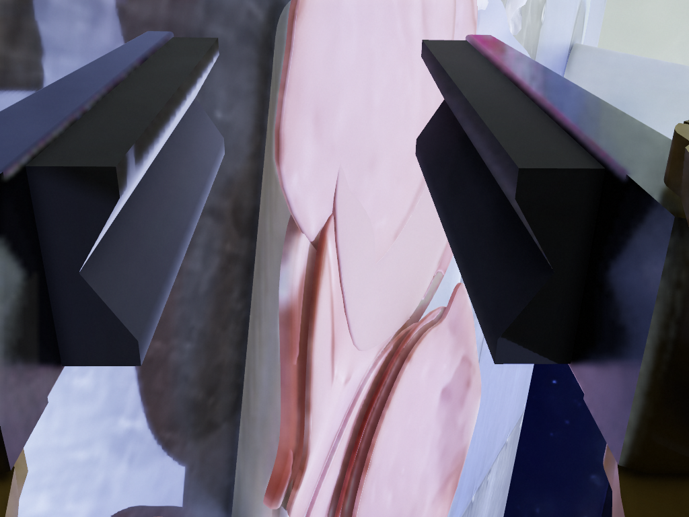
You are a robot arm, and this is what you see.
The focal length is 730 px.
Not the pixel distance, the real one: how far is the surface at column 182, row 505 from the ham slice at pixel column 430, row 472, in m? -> 0.129
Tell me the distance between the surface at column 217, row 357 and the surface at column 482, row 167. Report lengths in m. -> 0.128
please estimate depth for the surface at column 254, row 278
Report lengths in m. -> 0.212
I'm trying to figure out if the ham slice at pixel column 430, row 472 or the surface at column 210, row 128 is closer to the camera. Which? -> surface at column 210, row 128
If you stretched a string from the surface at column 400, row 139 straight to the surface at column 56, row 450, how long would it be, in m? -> 0.125
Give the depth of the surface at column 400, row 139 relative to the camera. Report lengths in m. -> 0.216
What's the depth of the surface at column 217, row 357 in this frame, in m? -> 0.205
